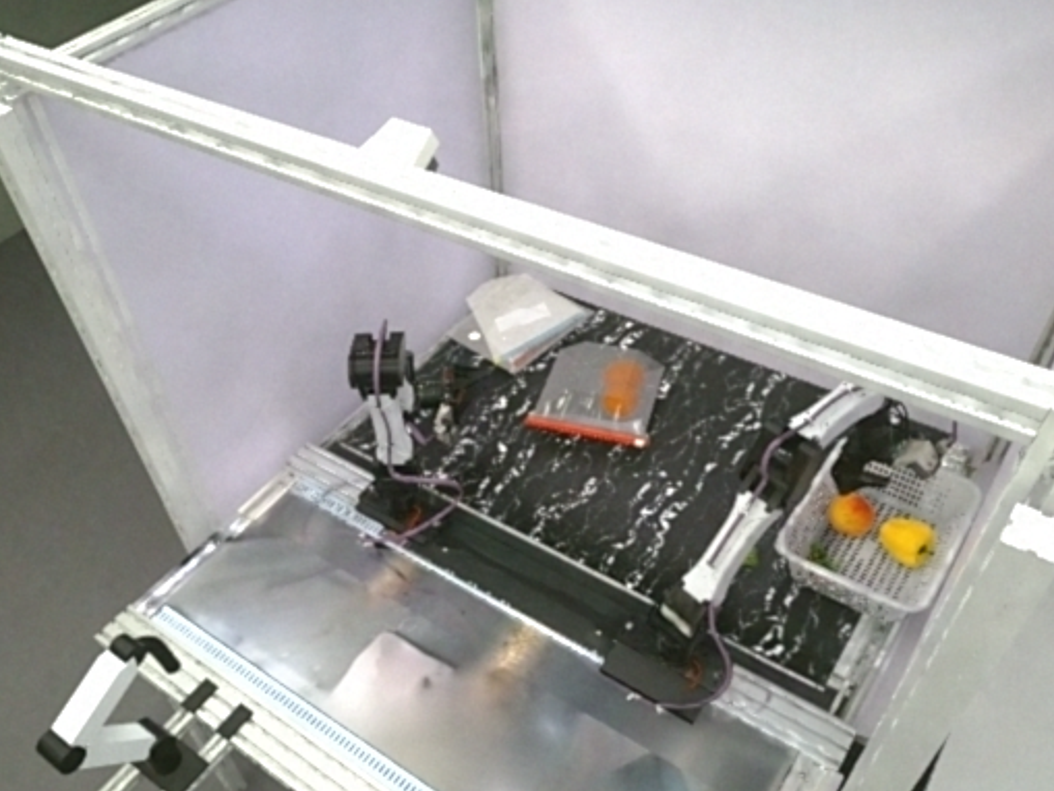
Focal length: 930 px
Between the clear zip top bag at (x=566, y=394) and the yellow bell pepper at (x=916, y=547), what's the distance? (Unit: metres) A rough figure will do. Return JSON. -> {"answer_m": 0.7}
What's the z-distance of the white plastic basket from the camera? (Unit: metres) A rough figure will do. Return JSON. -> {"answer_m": 1.7}
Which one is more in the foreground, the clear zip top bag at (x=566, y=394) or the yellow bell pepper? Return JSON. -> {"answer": "yellow bell pepper"}
